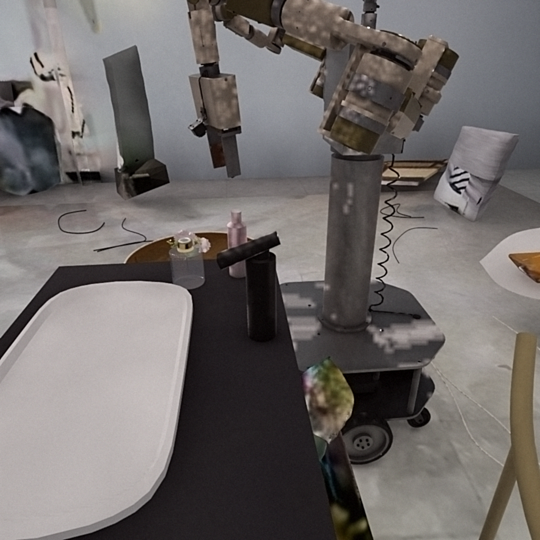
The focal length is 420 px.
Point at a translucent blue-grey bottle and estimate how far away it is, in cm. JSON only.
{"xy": [180, 260], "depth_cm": 82.8}
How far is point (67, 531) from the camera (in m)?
0.41
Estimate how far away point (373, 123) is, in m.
0.55
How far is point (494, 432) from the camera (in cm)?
151.8
